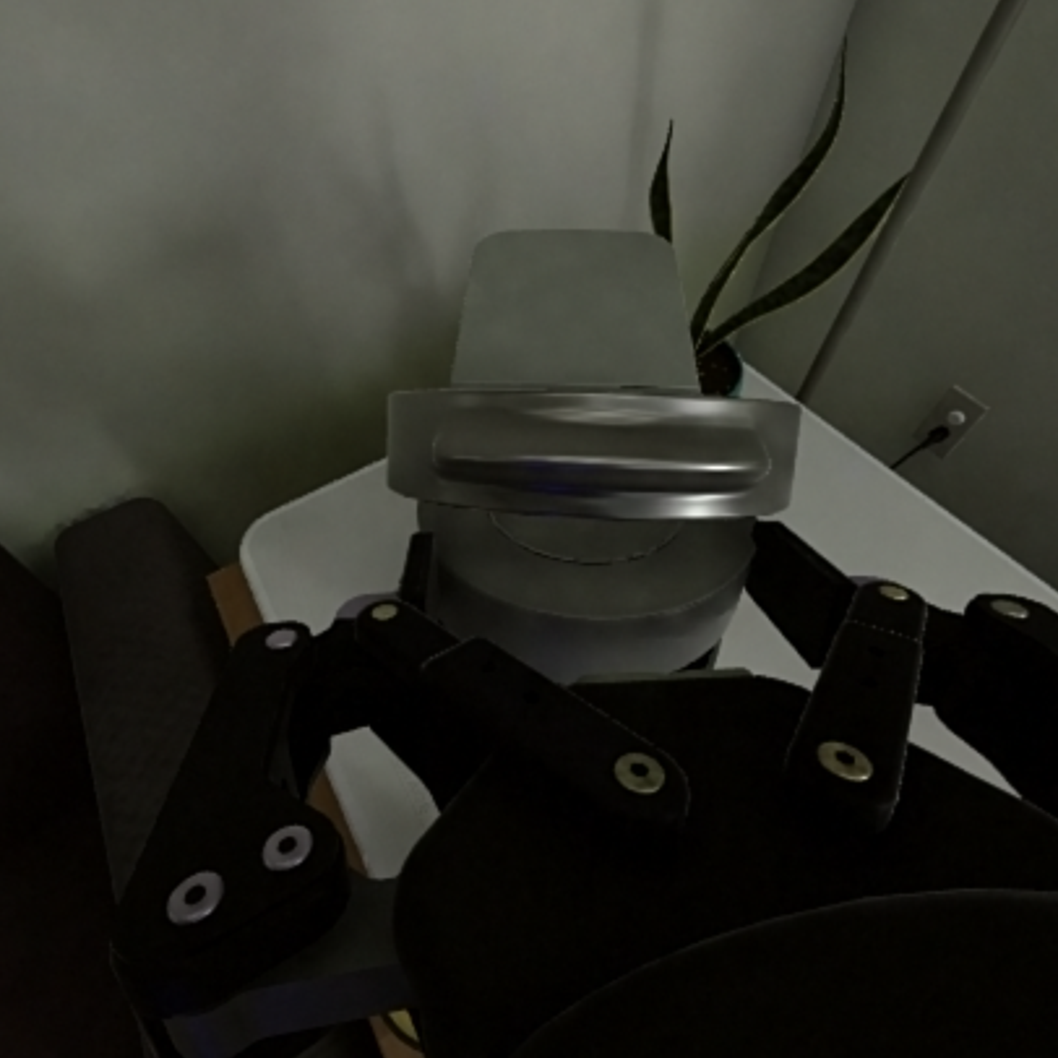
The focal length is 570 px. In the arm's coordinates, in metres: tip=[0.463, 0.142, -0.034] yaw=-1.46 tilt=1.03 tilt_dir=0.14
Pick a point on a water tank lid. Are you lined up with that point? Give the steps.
Water tank lid: at (569, 277)
Spot straight below the gripper: (580, 568)
Gap right in the picture ≈ 0.018 m
Gap up in the picture ≈ 0.181 m
Picture right, in the arm's axes = (cos(yaw), sin(yaw)) = (cos(-1.46), sin(-1.46)) = (0.111, -0.994)
Picture up, in the arm's axes = (-sin(yaw), cos(yaw)) = (0.994, 0.111)
Move = gap right · picture right + gap up · picture up = 0.018 · (0.111, -0.994) + 0.181 · (0.994, 0.111) = (0.182, 0.002) m
Target = tip + move = (0.463, 0.142) + (0.182, 0.002) = (0.645, 0.144) m
Distance to move = √(0.182² + 0.002²) = 0.182 m
Lined up (within 0.02 m)? 0.182 ≥ 0.02, so no
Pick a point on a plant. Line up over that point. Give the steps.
Plant: at (715, 381)
Spot straight below the gripper: (580, 568)
Gap right in the picture ≈ 0.183 m
Gap up in the picture ≈ 0.316 m
Picture right, in the arm's axes = (cos(yaw), sin(yaw)) = (cos(-1.46), sin(-1.46)) = (0.111, -0.994)
Picture up, in the arm's axes = (-sin(yaw), cos(yaw)) = (0.994, 0.111)
Move = gap right · picture right + gap up · picture up = 0.183 · (0.111, -0.994) + 0.316 · (0.994, 0.111) = (0.334, -0.147) m
Target = tip + move = (0.463, 0.142) + (0.334, -0.147) = (0.797, -0.005) m
Distance to move = √(0.334² + (-0.147)²) = 0.365 m
Lined up before the move (within 0.02 m)? 0.365 ≥ 0.02, so no
